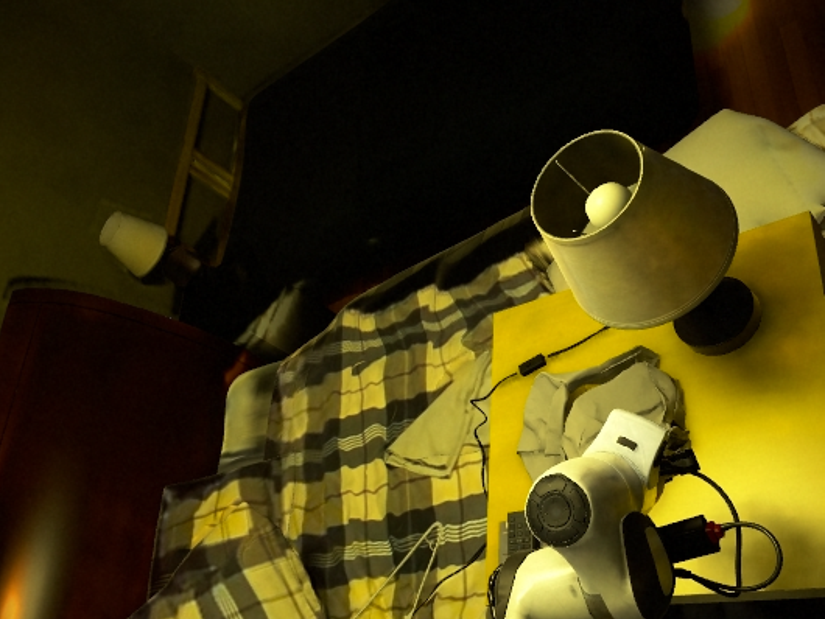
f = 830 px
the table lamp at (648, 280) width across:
21cm.
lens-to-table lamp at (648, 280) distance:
100cm.
